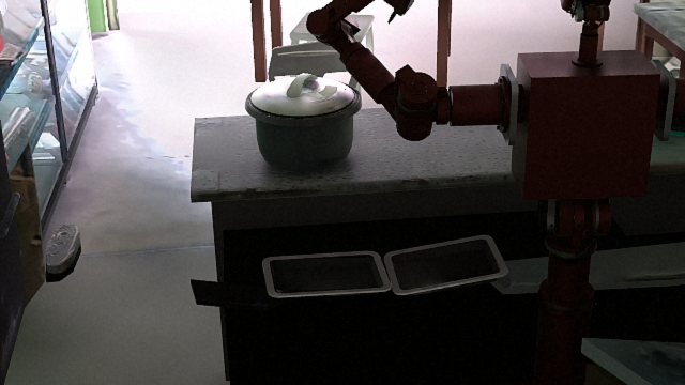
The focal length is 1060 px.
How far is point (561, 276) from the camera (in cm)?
259.2
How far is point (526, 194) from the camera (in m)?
2.443
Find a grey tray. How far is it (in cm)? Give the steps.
Pixel: (380, 270)
Edge pixels: (264, 277), (385, 270)
Span in the image = √((385 - 264)² + (277 - 270)²) = 121 px
Physical span ≈ 33.7 cm
Depth = focal length · physical span / span in the image = 1060 · 33.7 / 121 = 295.2 cm
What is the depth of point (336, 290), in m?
2.866
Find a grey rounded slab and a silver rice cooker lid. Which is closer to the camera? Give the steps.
Grey rounded slab: pixel (58, 244), depth ≈ 310.4 cm
Silver rice cooker lid: pixel (277, 96), depth ≈ 276.9 cm
Depths: 276.9 < 310.4
Closer: silver rice cooker lid
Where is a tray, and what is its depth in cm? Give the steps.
Pixel: (346, 279)
Edge pixels: (274, 277), (378, 270)
Span in the image = √((378 - 274)² + (277 - 270)²) = 104 px
Physical span ≈ 29.5 cm
Depth = focal length · physical span / span in the image = 1060 · 29.5 / 104 = 300.7 cm
